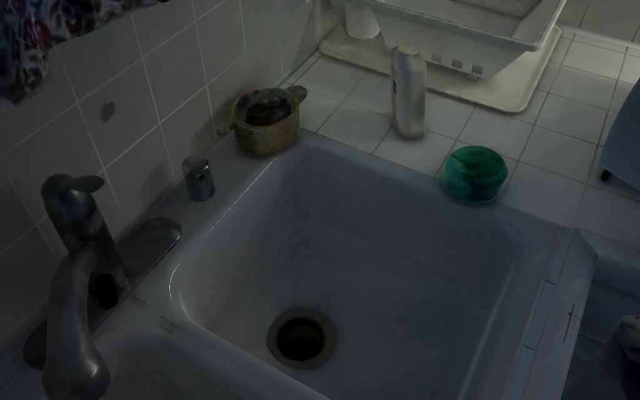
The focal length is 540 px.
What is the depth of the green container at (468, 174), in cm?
79.7
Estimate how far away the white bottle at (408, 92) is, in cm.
92.2
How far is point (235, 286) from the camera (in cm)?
92.8
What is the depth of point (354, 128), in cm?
96.7
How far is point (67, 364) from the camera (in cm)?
44.5
